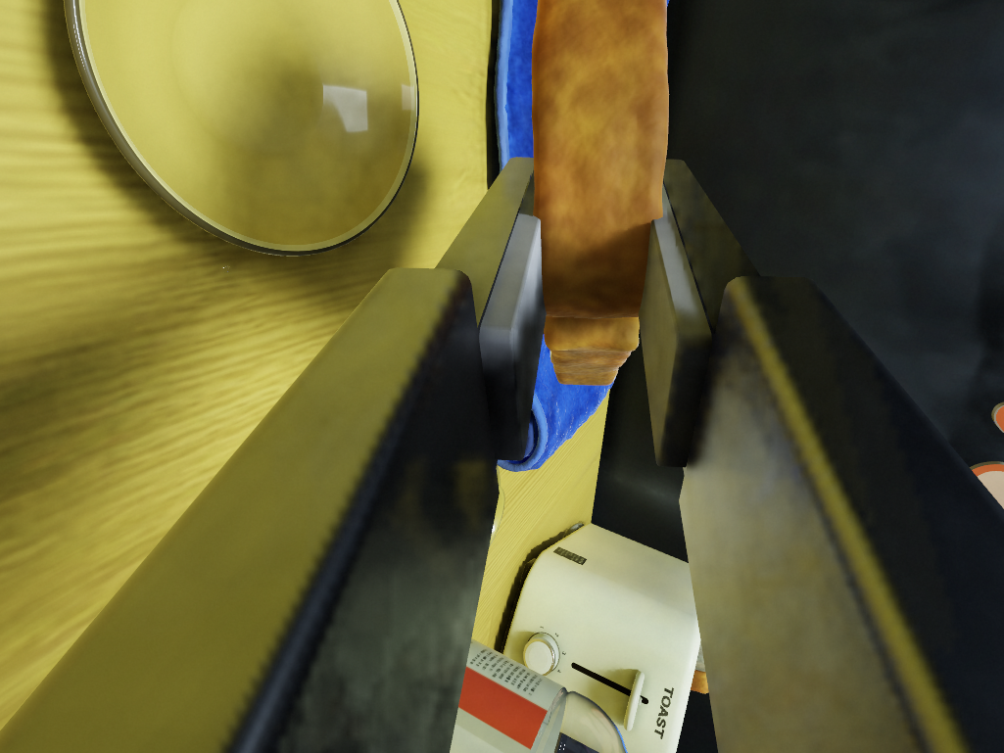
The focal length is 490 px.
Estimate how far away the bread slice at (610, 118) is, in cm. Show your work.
Physical size ≈ 1.7 cm
Edge pixels: (532, 118), (669, 118)
Size in the image = 669 - 532 = 137 px
Distance from the camera = focal length × physical size / size in the image = 490 × 1.7 / 137 = 6.1 cm
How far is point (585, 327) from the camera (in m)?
0.084
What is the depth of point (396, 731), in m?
0.026
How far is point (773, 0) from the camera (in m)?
0.435
